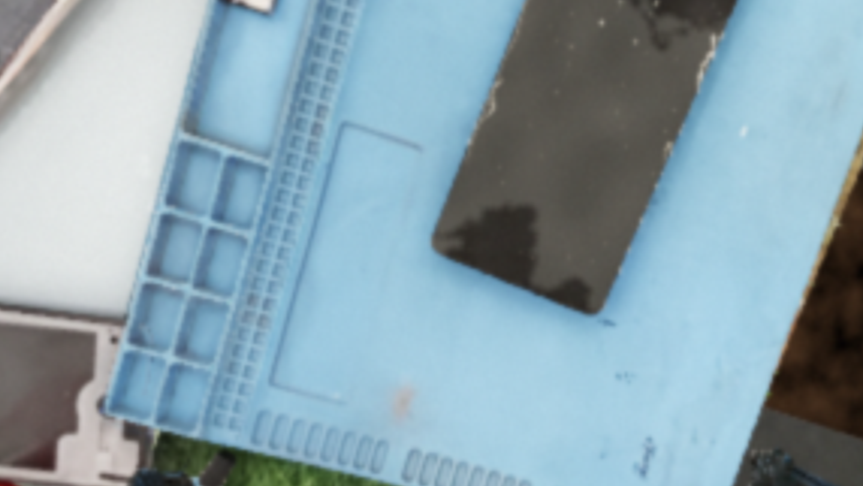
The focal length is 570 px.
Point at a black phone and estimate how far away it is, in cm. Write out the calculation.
Pixel: (553, 170)
Edge pixels: (503, 48), (684, 123)
Size in pixels = √((684 - 503)² + (123 - 48)²) = 196 px
Physical size ≈ 7.5 cm
Depth = focal length × physical size / size in pixels = 570 × 7.5 / 196 = 21.8 cm
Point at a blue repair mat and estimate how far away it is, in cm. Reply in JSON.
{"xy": [366, 110], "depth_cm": 22.4}
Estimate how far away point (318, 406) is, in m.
0.236
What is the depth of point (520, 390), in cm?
24.1
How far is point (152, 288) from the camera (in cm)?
22.6
